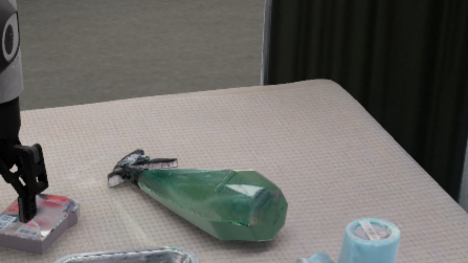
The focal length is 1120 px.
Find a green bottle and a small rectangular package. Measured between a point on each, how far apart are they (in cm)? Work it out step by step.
Green bottle: pixel (251, 212), depth ~ 141.2 cm
Small rectangular package: pixel (51, 218), depth ~ 148.6 cm
Difference across the image ~ 26.0 cm
Depth difference = 148.6 - 141.2 = 7.4 cm
Distance = sqrt(difference across the image**2 + depth difference**2) = sqrt(26.0**2 + 7.4**2) = 27.0 cm
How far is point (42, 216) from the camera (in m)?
1.491
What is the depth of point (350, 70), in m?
2.204
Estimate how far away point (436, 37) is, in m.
2.106
